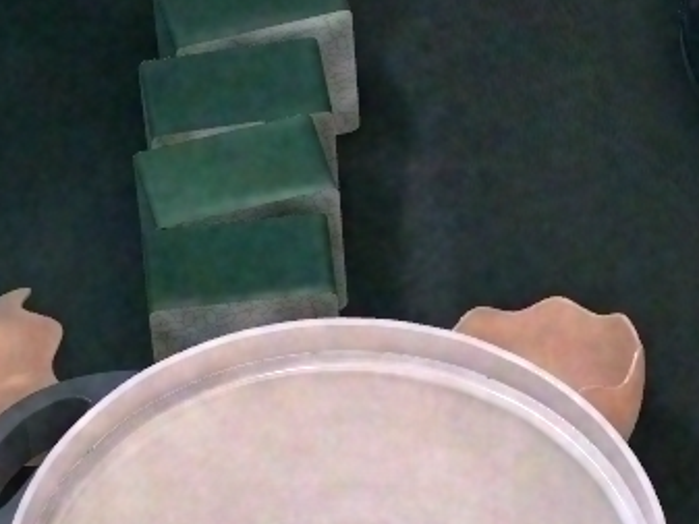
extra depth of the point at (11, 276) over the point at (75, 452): 146mm
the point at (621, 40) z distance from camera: 1122mm
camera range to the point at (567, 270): 1080mm
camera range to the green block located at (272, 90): 1067mm
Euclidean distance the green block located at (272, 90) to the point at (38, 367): 81mm
